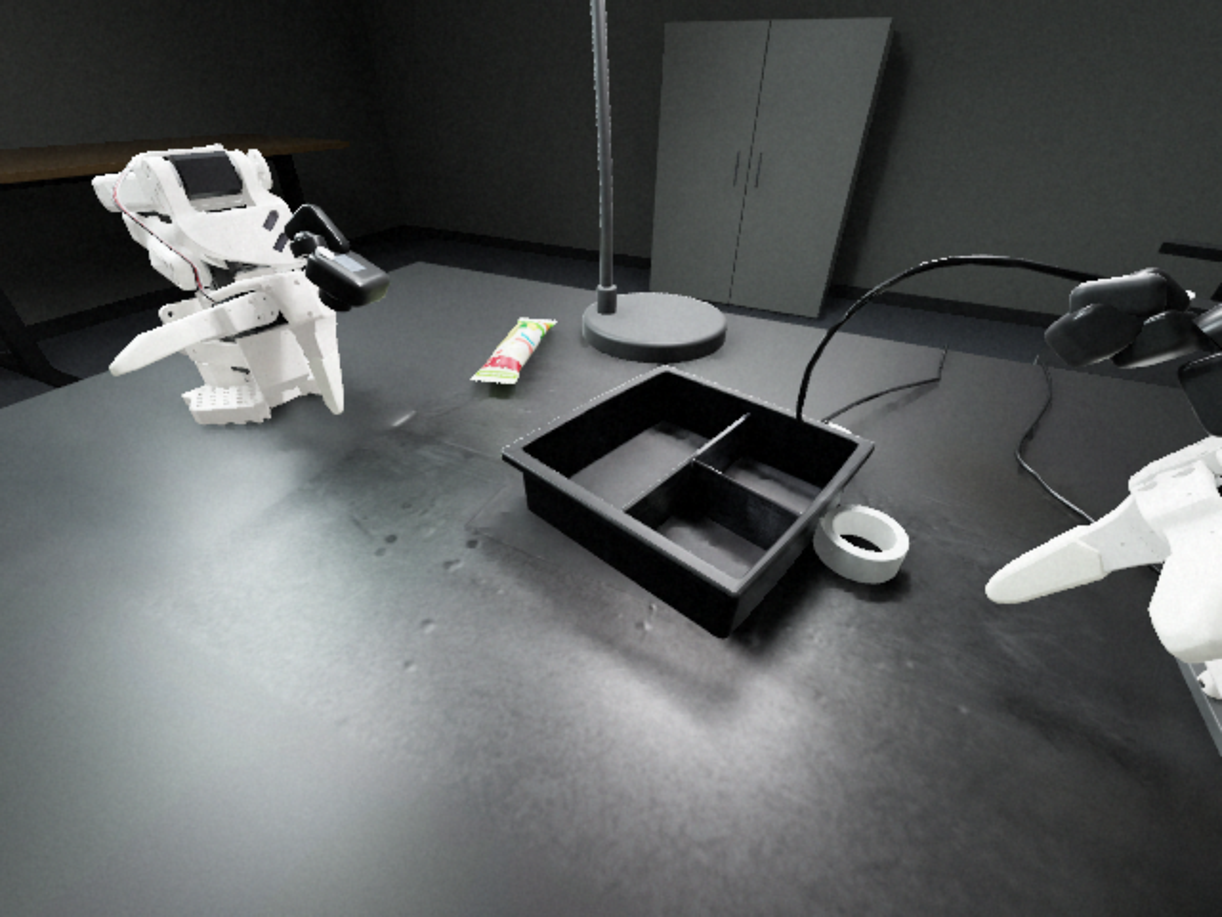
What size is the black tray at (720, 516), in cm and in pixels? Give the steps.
Real span ≈ 17.0 cm
Edge pixels: (589, 401), (805, 548)
Span in pixels = sqrt((805 - 589)^2 + (548 - 401)^2) = 261 px
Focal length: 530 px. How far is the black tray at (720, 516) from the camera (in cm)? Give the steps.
Depth = focal length * real span / span in pixels = 530 * 17.0 / 261 = 34.5 cm
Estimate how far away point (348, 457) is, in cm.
39.6
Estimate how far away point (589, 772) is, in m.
0.218
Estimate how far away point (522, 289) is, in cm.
72.1
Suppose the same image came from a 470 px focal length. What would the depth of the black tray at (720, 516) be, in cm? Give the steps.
Depth = focal length * real span / span in pixels = 470 * 17.0 / 261 = 30.6 cm
